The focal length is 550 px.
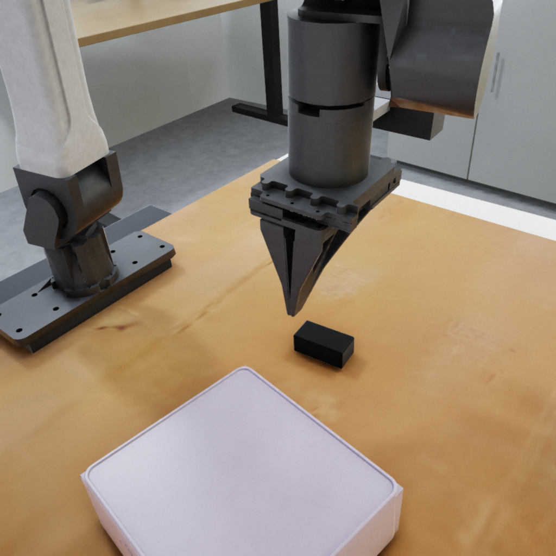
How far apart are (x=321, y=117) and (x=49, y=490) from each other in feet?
1.085

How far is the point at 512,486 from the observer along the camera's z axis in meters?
0.389

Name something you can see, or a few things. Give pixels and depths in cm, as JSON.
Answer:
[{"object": "black block", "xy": [332, 349], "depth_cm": 48.5}]

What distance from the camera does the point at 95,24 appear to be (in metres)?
1.946

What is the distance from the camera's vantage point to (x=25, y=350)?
1.757 feet

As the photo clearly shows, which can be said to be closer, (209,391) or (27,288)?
(209,391)

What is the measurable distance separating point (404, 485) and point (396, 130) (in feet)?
0.869

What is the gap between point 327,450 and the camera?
1.183 feet

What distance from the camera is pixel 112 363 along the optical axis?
1.687 ft

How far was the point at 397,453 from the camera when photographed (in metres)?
0.417

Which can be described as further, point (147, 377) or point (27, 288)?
point (27, 288)

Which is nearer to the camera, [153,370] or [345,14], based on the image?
[345,14]

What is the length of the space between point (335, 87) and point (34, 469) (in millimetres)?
356

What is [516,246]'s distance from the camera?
0.637m

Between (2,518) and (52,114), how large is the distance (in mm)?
309

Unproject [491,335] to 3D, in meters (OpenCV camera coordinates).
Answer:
(0.202, 0.054, 0.518)

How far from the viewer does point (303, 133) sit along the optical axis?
35.3 cm

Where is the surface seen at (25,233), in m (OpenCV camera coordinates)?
(-0.239, -0.042, 0.520)
